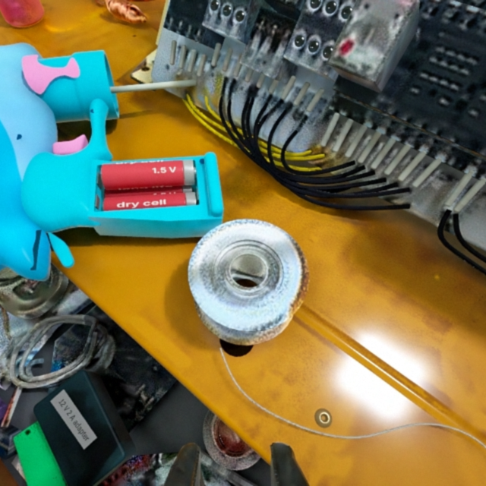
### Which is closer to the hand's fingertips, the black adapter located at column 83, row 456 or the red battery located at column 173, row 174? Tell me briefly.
The answer is the red battery.

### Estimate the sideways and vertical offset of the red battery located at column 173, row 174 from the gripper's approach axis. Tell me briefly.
The gripper should go 3.3 centimetres left and 5.7 centimetres up.

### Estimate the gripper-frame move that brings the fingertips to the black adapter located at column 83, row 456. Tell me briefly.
You'd move 9.8 centimetres left, 12.6 centimetres down and 9.1 centimetres forward.

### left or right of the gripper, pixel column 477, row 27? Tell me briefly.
Confirmed: right.

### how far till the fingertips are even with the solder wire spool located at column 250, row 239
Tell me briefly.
Approx. 8.7 centimetres.

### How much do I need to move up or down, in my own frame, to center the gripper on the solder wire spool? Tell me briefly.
A correction of 3.1 centimetres up.

